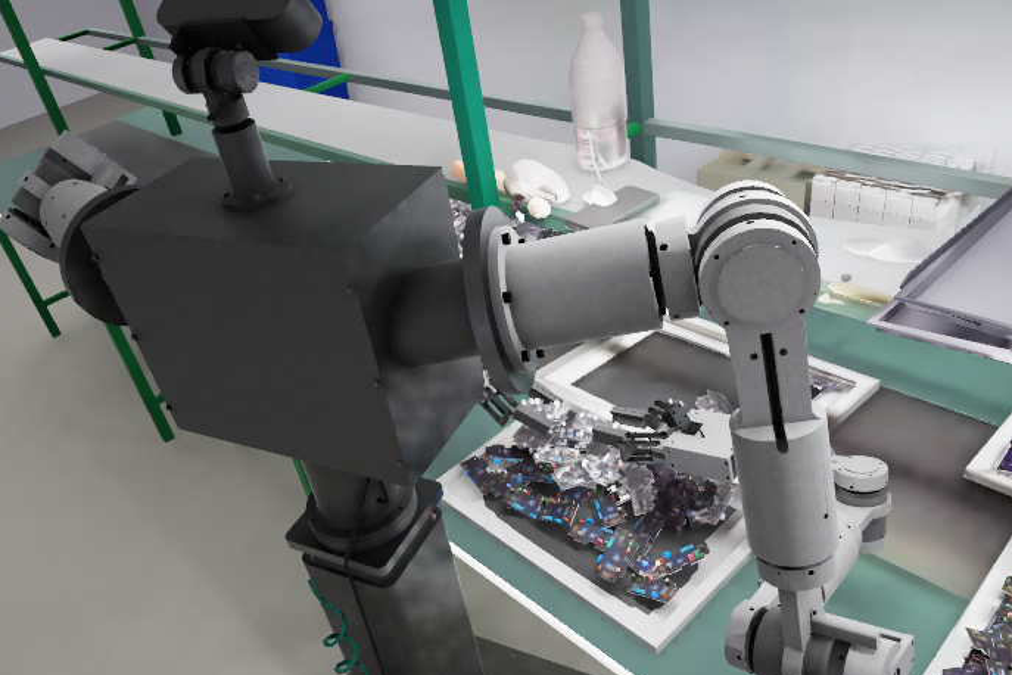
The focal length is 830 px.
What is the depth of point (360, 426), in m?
0.778
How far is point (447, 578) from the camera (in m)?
1.095
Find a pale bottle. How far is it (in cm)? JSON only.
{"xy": [601, 128], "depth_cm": 134.4}
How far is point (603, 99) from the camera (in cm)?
131.4
